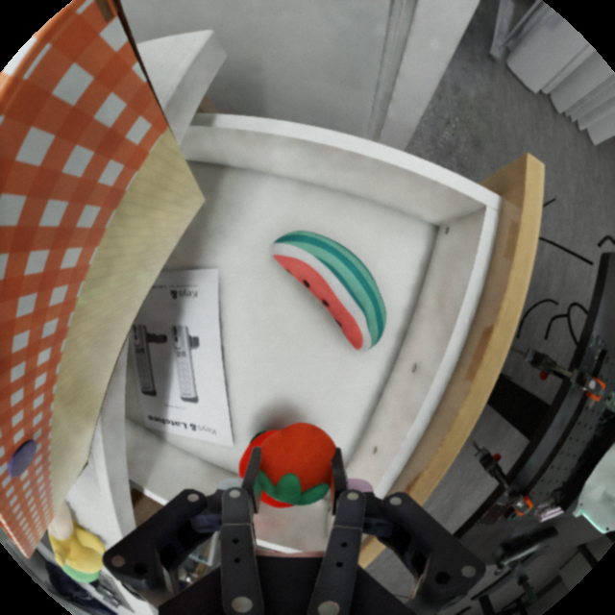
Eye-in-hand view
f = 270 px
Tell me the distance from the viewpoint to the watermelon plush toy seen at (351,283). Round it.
About 8 in.
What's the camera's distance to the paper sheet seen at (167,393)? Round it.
About 11 in.
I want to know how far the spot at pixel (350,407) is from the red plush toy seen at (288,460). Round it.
About 7 in.
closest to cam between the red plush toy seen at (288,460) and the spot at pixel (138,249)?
The spot at pixel (138,249).
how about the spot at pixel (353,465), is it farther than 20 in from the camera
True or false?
False.
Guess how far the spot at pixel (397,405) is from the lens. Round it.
About 9 in.
